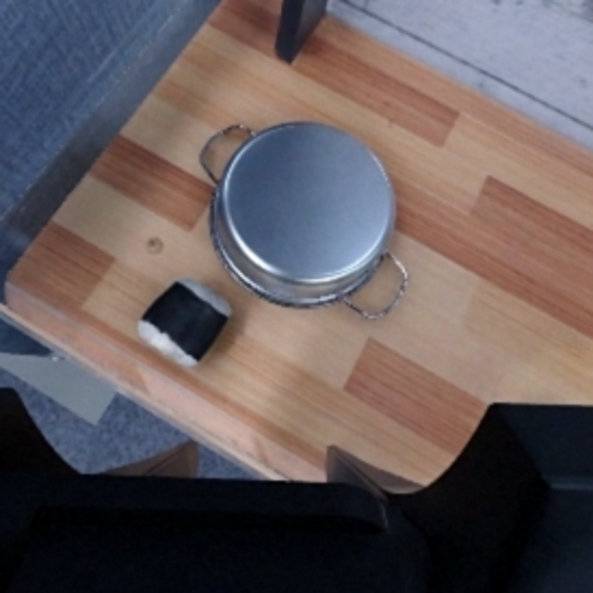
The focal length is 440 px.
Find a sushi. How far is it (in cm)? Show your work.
Location: (198, 308)
Endpoints: (162, 350), (209, 288)
Size in the image = sqrt((209 - 162)^2 + (350 - 288)^2) = 78 px
True size ≈ 3.3 cm
Distance = focal length * true size / size in the image = 440 * 3.3 / 78 = 18.6 cm
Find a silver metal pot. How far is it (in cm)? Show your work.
Location: (338, 213)
Endpoints: (210, 235), (395, 209)
Size in the image = sqrt((395 - 210)^2 + (235 - 209)^2) = 187 px
True size ≈ 9.4 cm
Distance = focal length * true size / size in the image = 440 * 9.4 / 187 = 22.1 cm
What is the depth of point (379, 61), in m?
0.27
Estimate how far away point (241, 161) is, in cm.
21.2
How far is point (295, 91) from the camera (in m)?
0.26
